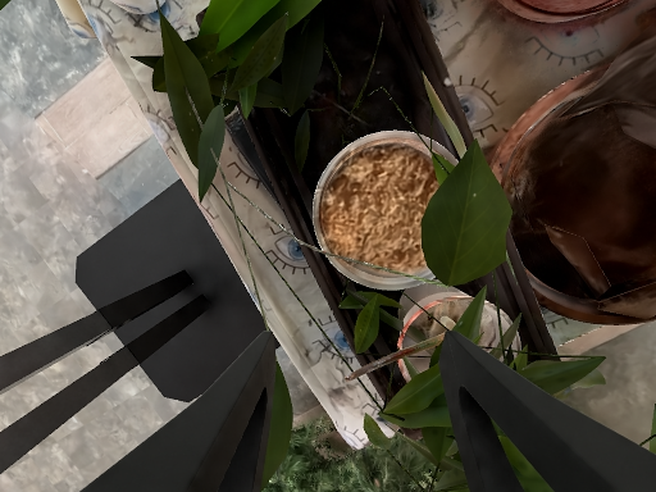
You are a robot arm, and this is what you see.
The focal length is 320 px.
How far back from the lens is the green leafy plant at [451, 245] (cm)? 11.3 cm.
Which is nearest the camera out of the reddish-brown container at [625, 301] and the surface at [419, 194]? The surface at [419, 194].
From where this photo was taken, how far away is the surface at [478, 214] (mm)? 111 mm.
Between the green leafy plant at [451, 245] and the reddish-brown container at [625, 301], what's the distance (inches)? 12.2 in.
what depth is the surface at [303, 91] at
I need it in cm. 20.5 cm.
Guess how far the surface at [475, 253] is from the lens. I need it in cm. 11.3 cm.
